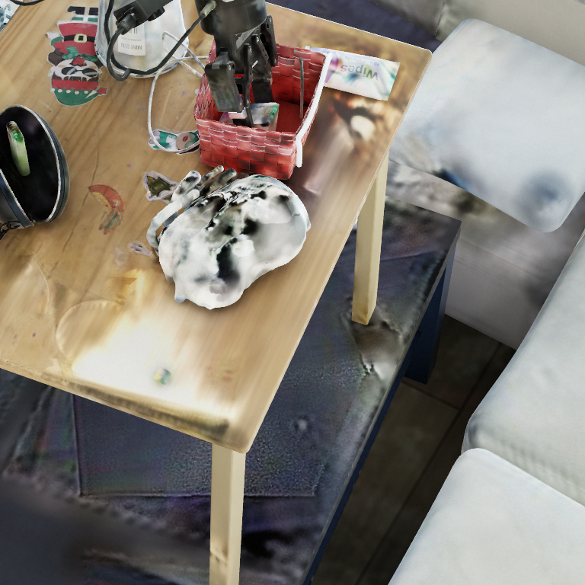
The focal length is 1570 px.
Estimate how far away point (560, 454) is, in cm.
220.2
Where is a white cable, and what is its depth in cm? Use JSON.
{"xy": [200, 58], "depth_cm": 186.7}
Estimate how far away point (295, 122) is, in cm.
184.8
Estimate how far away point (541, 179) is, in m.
2.419
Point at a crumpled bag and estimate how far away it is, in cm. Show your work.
Position in the image: (209, 271)
Edges: (164, 272), (283, 183)
Apparent span = √((283 − 164)² + (272 − 183)²) = 149 px
Physical span ≈ 16.0 cm
Depth = focal length × physical span ÷ apparent span = 1570 × 16.0 ÷ 149 = 168.6 cm
